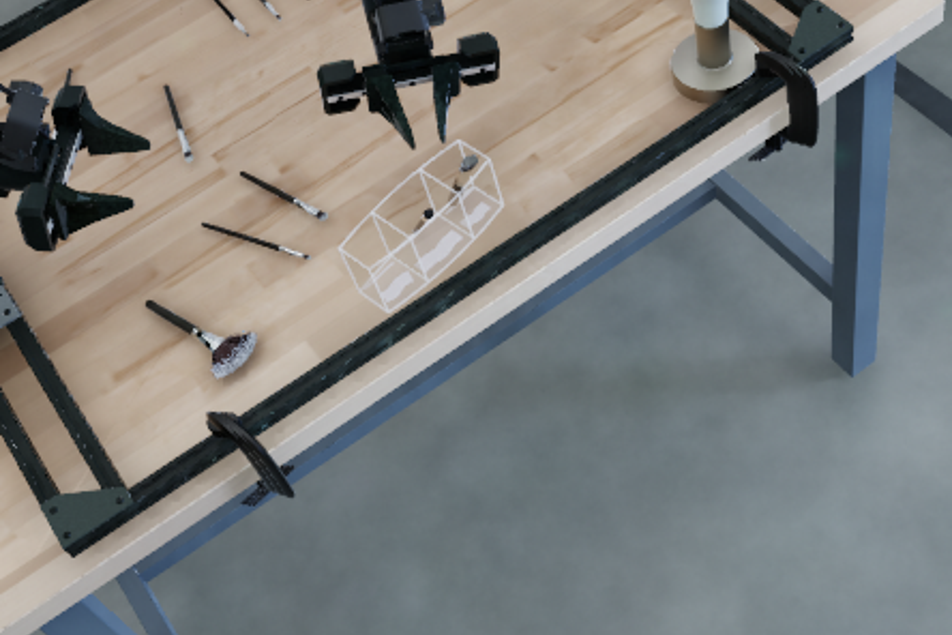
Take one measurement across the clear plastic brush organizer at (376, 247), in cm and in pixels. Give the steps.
Physical span ~ 19.3 cm
Edge pixels: (358, 290), (489, 158)
Span in the image = sqrt((489 - 358)**2 + (290 - 158)**2) = 186 px
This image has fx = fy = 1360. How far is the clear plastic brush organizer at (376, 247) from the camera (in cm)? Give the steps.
Distance from the camera = focal length * physical span / span in the image = 1360 * 19.3 / 186 = 141.1 cm
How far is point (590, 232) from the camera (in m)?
1.429
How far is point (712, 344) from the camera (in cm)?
223.0
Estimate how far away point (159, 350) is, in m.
1.441
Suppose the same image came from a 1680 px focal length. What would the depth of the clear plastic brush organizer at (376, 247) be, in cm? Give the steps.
Distance from the camera = focal length * physical span / span in the image = 1680 * 19.3 / 186 = 174.3 cm
